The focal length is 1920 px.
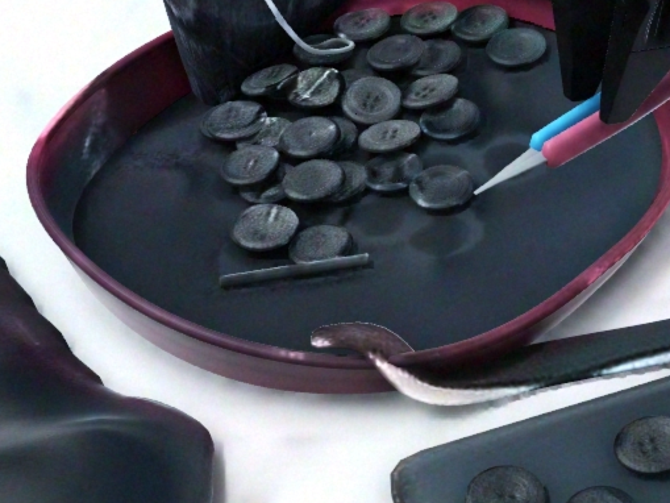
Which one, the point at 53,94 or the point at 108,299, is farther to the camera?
the point at 53,94

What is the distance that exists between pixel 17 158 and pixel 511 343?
25.3 centimetres

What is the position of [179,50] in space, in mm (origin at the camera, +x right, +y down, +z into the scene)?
(-65, -84, 799)

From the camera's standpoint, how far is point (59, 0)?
2.909 feet

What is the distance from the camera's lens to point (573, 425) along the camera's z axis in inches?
24.57

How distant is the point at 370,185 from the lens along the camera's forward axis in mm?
736

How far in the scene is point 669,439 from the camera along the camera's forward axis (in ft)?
1.997

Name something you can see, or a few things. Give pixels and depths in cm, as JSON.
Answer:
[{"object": "dark button", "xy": [508, 497], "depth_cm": 60.3}]

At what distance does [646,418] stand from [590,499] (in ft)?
0.123

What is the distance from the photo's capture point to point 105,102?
0.783 m

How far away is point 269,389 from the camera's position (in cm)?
67.5

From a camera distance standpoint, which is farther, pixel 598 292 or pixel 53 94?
pixel 53 94

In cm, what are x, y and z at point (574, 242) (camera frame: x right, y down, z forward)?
(8.7, -0.3, 69.8)

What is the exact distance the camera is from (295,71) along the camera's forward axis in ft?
2.581

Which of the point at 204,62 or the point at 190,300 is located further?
the point at 204,62

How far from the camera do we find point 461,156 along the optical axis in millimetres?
745

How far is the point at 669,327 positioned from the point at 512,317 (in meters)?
0.055

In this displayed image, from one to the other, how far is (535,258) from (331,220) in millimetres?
83
